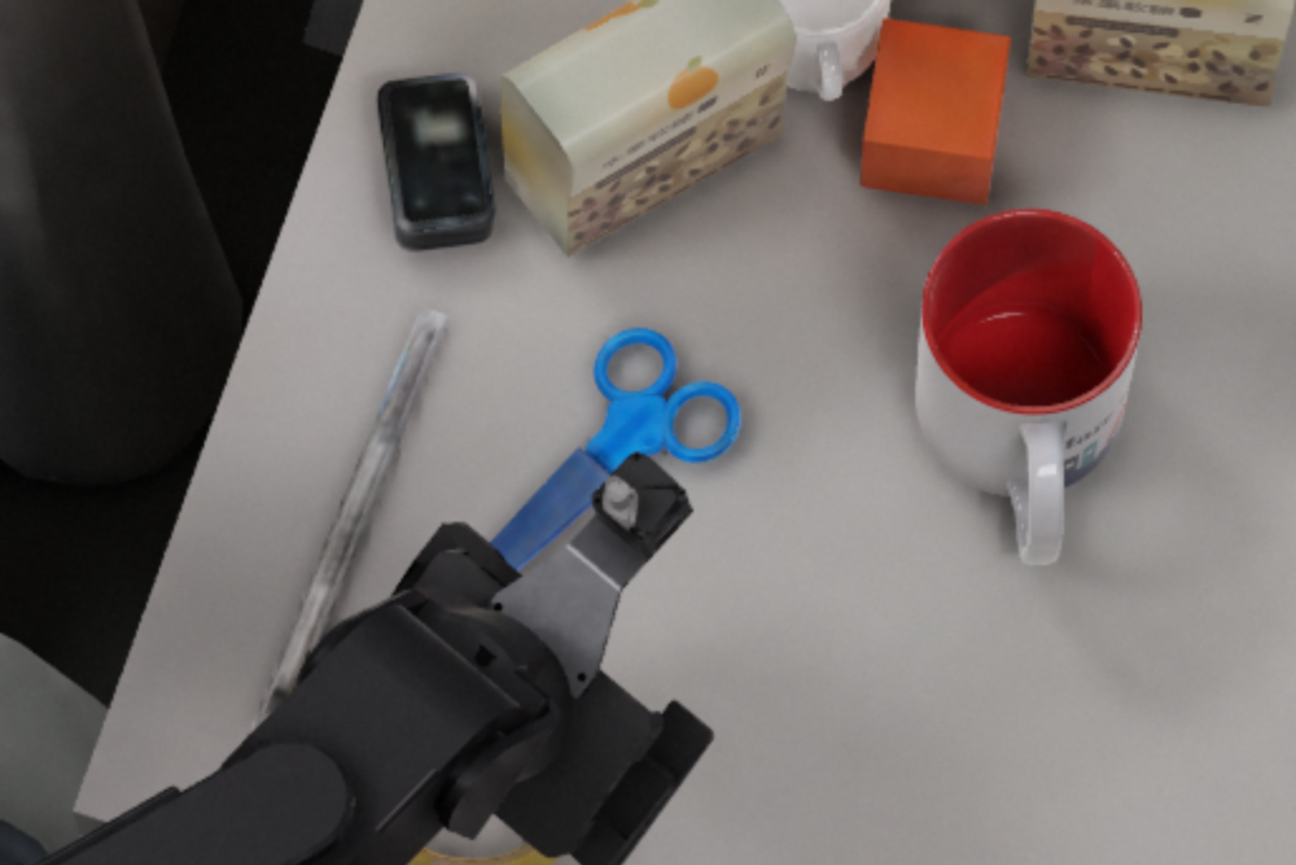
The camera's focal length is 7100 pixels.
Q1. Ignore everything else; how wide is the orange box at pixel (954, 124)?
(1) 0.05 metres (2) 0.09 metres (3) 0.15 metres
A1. 1

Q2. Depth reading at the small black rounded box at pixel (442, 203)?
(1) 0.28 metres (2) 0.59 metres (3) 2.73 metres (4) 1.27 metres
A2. 3

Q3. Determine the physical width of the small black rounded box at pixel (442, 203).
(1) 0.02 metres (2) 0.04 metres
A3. 2

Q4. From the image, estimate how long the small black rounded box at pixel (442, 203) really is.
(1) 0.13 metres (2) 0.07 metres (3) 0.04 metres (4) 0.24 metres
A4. 2

